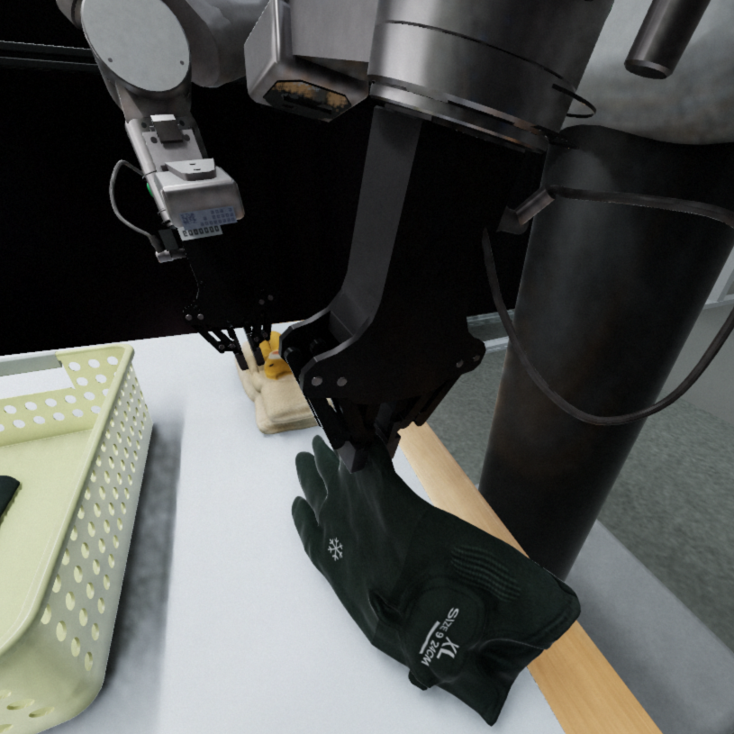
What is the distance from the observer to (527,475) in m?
0.316

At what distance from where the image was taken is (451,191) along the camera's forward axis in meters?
0.113

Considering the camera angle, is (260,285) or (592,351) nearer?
(592,351)

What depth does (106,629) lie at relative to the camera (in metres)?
0.208

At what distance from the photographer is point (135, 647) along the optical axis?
208 mm

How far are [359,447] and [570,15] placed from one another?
6.02 inches

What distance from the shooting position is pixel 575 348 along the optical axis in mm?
248

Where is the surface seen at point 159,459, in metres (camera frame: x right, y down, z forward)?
(-0.185, 0.087, 0.347)

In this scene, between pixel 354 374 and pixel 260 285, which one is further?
pixel 260 285

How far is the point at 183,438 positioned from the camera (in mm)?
373

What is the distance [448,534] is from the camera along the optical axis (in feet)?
0.522

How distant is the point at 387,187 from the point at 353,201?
52.12 inches

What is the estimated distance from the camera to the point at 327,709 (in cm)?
17.4

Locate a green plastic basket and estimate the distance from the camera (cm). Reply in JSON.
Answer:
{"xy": [84, 466], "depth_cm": 22.3}

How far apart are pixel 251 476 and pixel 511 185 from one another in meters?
0.293

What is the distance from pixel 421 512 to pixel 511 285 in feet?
5.740

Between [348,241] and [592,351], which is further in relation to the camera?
[348,241]

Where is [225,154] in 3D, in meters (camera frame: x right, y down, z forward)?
(-0.402, -0.617, 1.197)
